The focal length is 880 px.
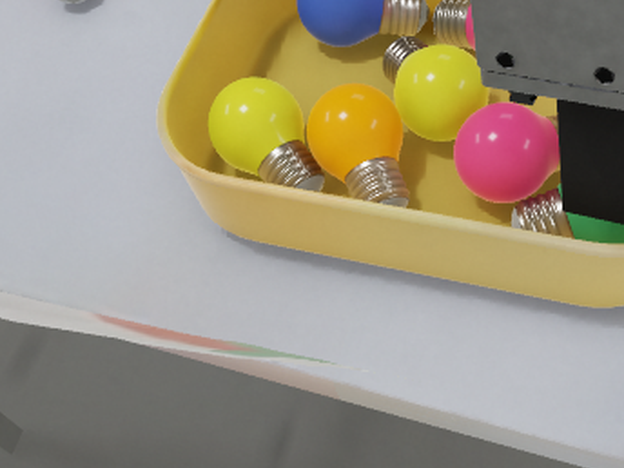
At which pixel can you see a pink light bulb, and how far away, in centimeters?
(507, 173), 36.1 centimeters

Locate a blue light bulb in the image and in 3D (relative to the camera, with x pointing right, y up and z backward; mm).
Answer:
(332, 6), at (10, 109, -431)

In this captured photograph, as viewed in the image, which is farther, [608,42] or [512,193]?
[512,193]

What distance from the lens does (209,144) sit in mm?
434

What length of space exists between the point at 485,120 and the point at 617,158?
0.085m

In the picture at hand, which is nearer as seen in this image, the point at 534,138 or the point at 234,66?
the point at 534,138

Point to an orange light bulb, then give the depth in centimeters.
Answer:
(352, 153), 38.2 centimeters

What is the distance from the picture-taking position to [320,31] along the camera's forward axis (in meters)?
0.442

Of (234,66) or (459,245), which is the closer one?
(459,245)

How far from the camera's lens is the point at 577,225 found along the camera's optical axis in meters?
0.349

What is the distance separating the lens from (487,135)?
0.362 meters

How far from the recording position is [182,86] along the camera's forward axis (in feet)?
1.324

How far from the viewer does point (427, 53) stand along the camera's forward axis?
393mm

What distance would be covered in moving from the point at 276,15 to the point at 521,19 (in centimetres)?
27.0

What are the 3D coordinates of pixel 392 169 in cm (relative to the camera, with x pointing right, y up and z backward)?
(3.5, 2.8, -38.4)

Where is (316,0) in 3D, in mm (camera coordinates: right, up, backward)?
(3, 112, -433)

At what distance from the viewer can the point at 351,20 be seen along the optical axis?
0.434m

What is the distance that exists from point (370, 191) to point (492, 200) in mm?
53

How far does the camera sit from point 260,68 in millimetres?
464

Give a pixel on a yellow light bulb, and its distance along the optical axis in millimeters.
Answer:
(271, 146), 394 millimeters
